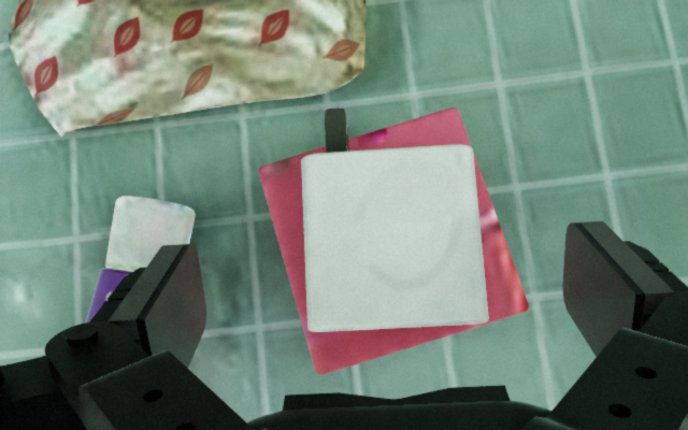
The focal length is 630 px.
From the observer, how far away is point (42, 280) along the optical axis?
0.281m

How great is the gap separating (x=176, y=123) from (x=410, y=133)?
129 mm

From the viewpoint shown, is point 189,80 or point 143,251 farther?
point 189,80

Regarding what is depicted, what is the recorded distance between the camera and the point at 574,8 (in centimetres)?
29.1

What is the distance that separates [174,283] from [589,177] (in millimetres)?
206

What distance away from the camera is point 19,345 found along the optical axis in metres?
0.275

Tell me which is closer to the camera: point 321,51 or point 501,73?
point 321,51

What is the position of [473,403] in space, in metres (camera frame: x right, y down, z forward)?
(0.017, 0.025, 0.084)

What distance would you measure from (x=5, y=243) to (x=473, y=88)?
0.222 metres

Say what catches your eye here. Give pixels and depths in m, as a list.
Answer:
- white adapter (362,228): 0.177 m

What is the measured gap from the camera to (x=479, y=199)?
205 mm

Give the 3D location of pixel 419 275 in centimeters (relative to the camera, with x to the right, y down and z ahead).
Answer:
(2.1, 1.7, 17.4)

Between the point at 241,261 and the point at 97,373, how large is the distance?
0.182 meters

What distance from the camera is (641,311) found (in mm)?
109

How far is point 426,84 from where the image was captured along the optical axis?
0.288 m

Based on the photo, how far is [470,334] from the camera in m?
0.266

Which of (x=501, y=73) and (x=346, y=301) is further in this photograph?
(x=501, y=73)

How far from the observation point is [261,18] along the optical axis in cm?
26.5
